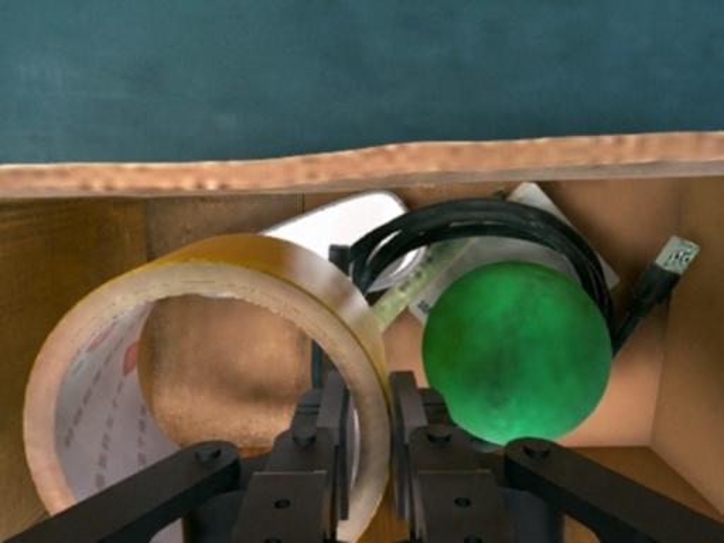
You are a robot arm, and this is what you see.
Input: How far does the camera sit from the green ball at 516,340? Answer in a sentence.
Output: The distance from the camera to the green ball at 516,340 is 0.17m.
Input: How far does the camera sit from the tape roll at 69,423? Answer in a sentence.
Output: The distance from the camera to the tape roll at 69,423 is 0.15m.
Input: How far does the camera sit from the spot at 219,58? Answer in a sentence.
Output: The distance from the camera to the spot at 219,58 is 0.23m.
